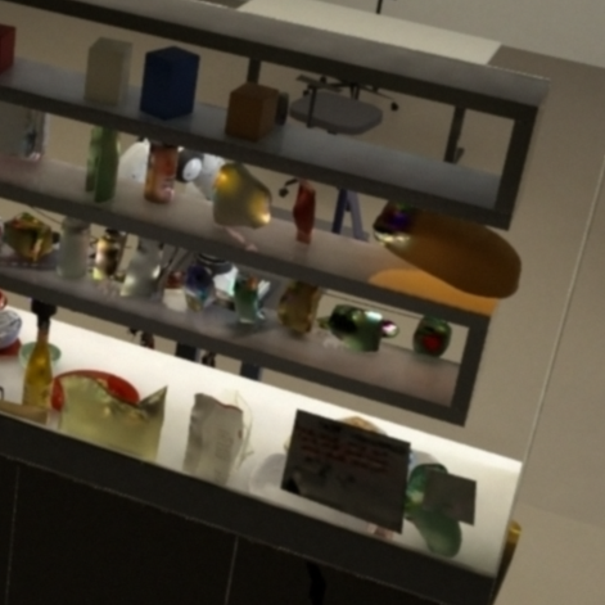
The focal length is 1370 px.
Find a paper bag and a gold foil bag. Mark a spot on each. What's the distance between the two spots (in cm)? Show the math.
Paper bag: at (216, 455), depth ≈ 334.6 cm
Gold foil bag: at (80, 418), depth ≈ 342.0 cm
Offset across the image ≈ 34.7 cm
Depth offset = 342.0 - 334.6 = 7.4 cm
Total distance = √(offset across the image² + depth offset²) = √(34.7² + 7.4²) = 35.5 cm
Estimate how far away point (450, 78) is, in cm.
282.5
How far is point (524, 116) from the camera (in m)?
2.744
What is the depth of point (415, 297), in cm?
296.4
